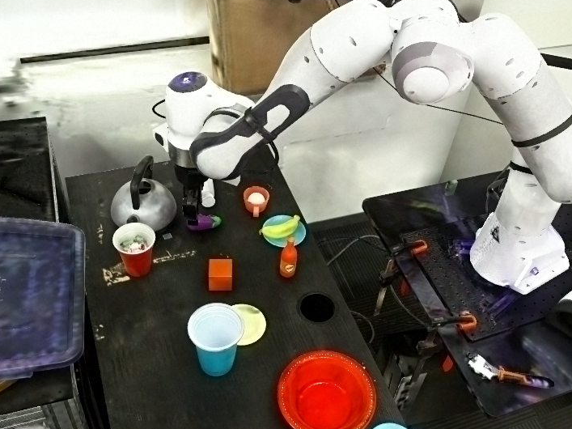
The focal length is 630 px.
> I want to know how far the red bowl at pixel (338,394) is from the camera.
Maybe 1.18 m.
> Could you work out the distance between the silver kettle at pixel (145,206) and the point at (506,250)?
About 0.76 m apart.
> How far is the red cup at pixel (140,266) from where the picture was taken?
Somewhere near 1.30 m.
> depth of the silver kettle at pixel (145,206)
I'd estimate 1.37 m.
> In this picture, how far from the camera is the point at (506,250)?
The depth is 1.25 m.
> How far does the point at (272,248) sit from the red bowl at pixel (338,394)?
0.38 m
